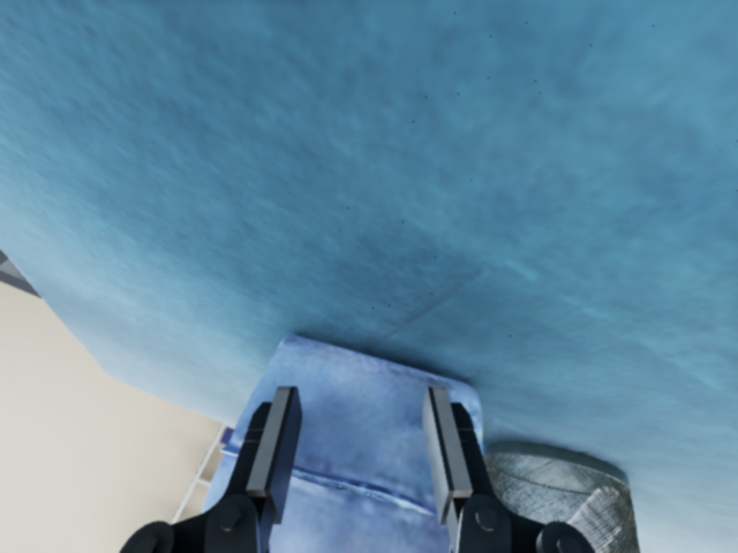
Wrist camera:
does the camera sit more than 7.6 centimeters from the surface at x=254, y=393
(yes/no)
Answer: Yes
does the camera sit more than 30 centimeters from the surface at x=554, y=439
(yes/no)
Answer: No
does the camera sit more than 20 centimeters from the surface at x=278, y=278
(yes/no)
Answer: No
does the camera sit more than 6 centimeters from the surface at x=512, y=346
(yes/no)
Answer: Yes
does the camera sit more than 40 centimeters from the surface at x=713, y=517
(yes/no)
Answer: No
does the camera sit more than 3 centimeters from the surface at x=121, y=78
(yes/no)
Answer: Yes
